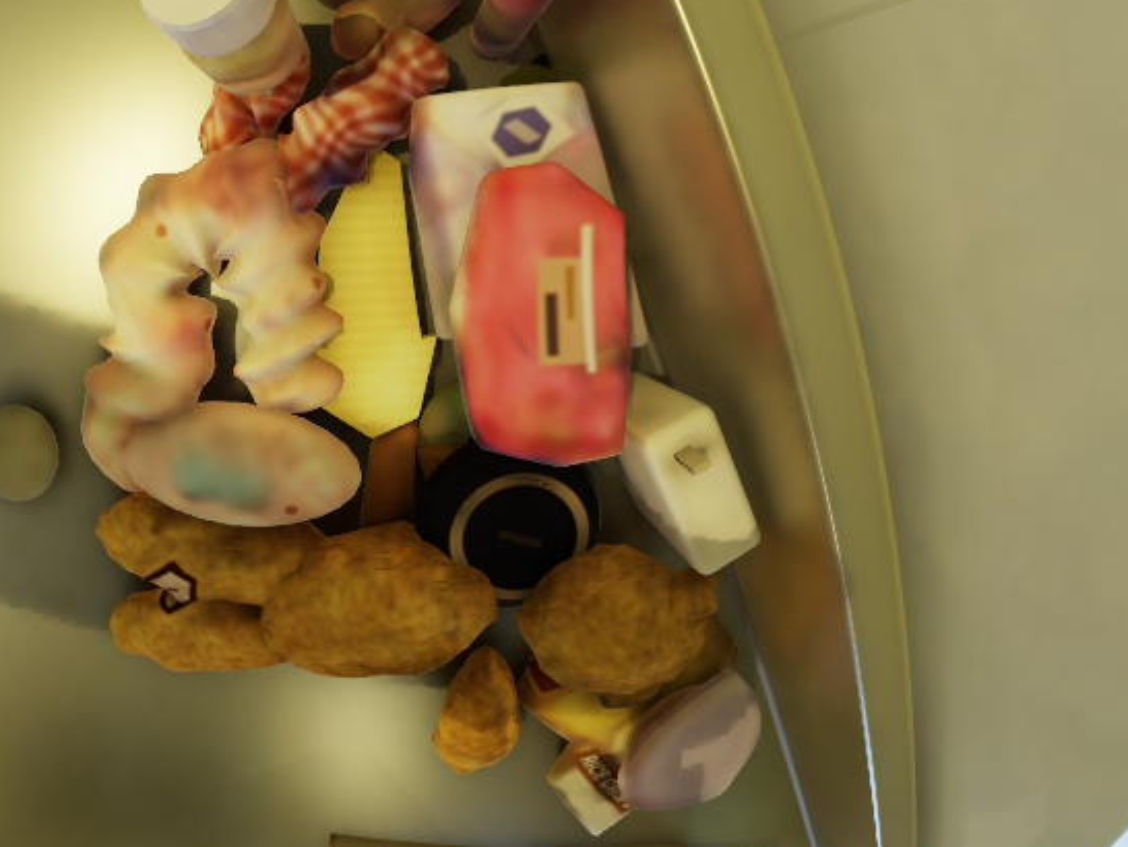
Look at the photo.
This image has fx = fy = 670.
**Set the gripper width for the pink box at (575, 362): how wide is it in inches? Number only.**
2.0

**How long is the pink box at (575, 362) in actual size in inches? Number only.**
3.5

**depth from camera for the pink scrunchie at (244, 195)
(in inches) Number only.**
6.5

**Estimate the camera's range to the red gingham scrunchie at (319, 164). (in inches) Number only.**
7.0

